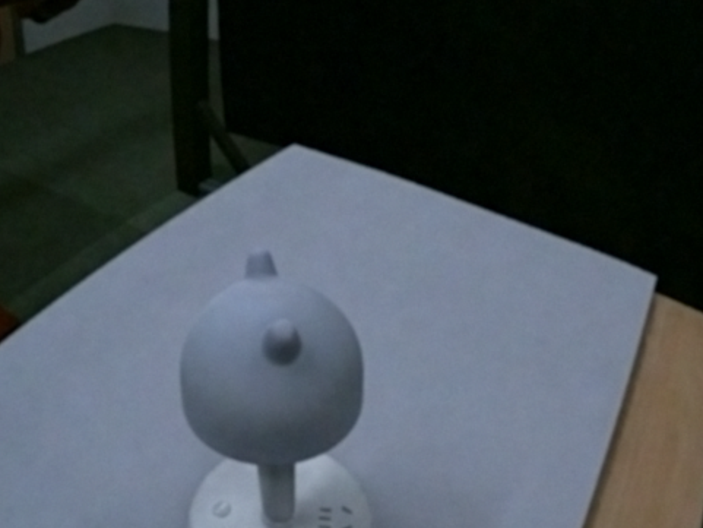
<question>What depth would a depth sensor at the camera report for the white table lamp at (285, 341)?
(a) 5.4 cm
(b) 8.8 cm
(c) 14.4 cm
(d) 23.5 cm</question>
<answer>d</answer>
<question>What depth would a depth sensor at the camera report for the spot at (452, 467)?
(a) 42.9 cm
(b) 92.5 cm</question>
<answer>a</answer>
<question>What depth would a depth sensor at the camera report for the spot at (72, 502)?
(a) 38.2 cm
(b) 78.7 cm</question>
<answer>a</answer>
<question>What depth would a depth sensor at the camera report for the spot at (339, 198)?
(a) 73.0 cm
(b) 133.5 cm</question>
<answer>a</answer>
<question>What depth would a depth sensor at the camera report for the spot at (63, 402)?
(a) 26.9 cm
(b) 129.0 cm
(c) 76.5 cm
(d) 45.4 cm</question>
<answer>d</answer>
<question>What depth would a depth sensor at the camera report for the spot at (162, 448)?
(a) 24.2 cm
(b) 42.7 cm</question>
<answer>b</answer>
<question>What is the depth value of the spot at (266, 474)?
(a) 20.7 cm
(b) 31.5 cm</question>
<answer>b</answer>
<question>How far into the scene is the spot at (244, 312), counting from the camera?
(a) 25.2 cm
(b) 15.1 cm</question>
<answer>a</answer>
